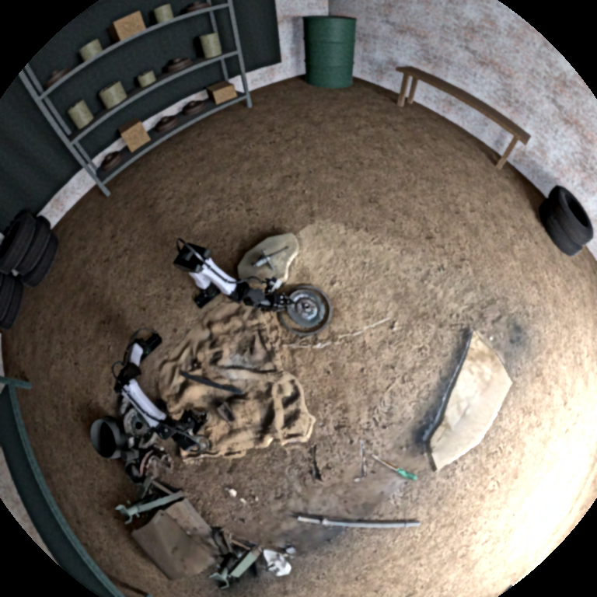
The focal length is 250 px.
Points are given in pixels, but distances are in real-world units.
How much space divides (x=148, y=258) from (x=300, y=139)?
54.88 inches

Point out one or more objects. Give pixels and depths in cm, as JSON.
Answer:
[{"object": "axle stand", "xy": [225, 567], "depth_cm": 51.7}, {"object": "long metal shaft", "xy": [363, 524], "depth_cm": 74.5}, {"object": "grey clutch disc", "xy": [297, 314], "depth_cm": 109.6}]

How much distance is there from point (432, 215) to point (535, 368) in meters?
1.156

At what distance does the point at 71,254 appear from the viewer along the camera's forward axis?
4.619 feet

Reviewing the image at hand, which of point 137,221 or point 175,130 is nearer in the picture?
point 137,221

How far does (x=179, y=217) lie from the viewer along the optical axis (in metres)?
1.414

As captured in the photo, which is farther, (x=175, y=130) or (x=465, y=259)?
(x=175, y=130)

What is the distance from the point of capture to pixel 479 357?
986 mm

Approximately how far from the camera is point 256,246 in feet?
4.009

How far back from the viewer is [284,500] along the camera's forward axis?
837mm

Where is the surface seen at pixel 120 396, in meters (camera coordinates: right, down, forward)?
(-0.958, 0.526, 1.022)

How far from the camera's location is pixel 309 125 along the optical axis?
5.649ft

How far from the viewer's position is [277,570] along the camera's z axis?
64.9cm

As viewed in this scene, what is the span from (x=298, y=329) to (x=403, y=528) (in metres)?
1.139

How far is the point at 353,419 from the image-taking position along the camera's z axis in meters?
0.960

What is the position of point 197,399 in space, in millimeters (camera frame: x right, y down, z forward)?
(-459, 463, 1000)

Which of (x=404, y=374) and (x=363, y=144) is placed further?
(x=363, y=144)

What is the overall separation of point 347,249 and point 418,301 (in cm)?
45.9
